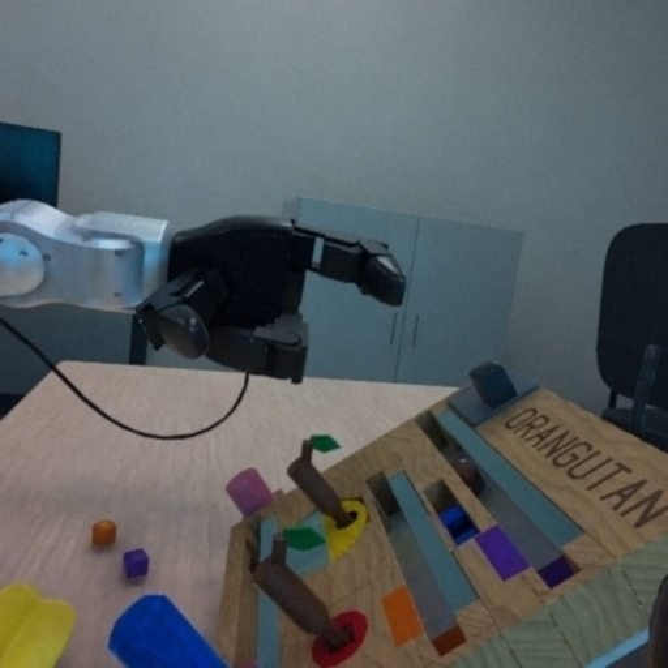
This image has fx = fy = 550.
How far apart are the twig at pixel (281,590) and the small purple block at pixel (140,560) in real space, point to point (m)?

0.221 m.

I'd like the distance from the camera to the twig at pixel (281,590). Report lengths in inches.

7.0 in.

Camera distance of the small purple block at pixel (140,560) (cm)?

35.8 cm.

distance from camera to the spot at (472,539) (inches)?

7.7 in.

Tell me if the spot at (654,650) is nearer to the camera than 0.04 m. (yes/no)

No.

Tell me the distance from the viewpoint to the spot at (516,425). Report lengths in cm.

24.8 cm.

